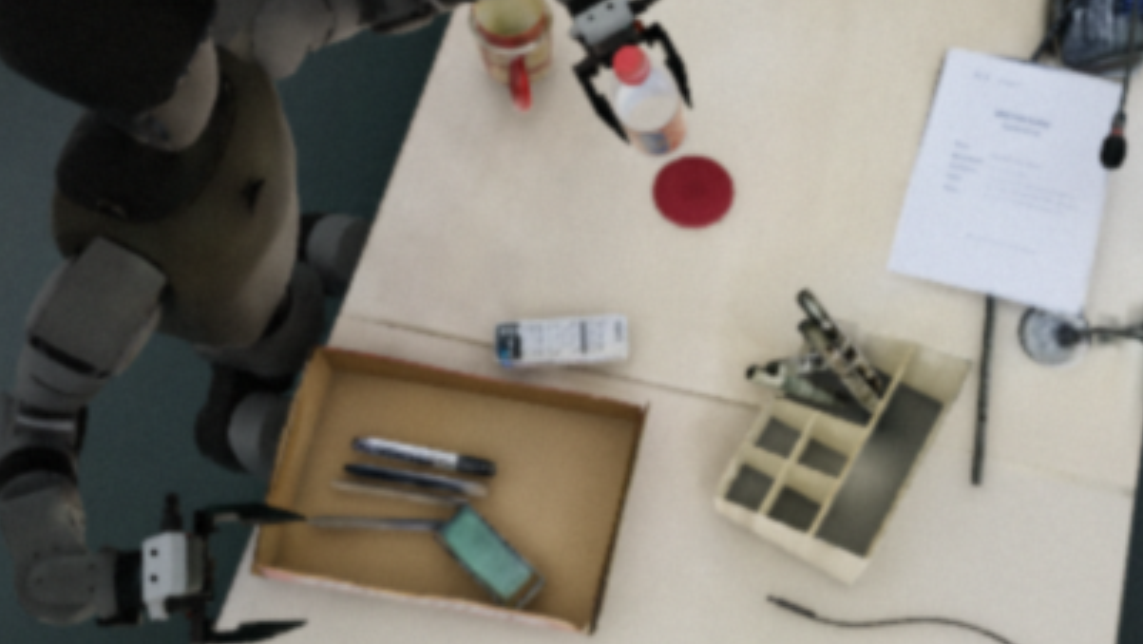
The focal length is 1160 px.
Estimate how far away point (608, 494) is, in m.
1.16
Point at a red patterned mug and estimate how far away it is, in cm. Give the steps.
Location: (505, 52)
Opposite edges: (482, 62), (555, 41)
Span in pixels = √((555 - 482)² + (62 - 41)²) = 76 px
True span ≈ 8.4 cm
Distance = focal length · true span / span in pixels = 1160 · 8.4 / 76 = 128.2 cm
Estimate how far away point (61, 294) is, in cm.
87.0
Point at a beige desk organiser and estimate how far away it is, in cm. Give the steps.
Location: (808, 505)
Opposite edges: (781, 547), (896, 336)
Span in pixels = √((896 - 781)² + (547 - 336)²) = 240 px
True span ≈ 23.6 cm
Distance = focal length · true span / span in pixels = 1160 · 23.6 / 240 = 114.1 cm
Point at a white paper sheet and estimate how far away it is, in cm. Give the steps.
Location: (1013, 237)
Opposite edges: (915, 154), (1104, 202)
Span in pixels = √((1104 - 915)² + (202 - 154)²) = 195 px
True span ≈ 21.1 cm
Distance = focal length · true span / span in pixels = 1160 · 21.1 / 195 = 125.5 cm
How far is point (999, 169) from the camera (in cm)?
127.9
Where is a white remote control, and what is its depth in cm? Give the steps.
Location: (548, 351)
Opposite edges: (496, 345), (626, 336)
Span in pixels = √((626 - 496)² + (345 - 336)²) = 130 px
True span ≈ 13.3 cm
Distance = focal length · true span / span in pixels = 1160 · 13.3 / 130 = 118.7 cm
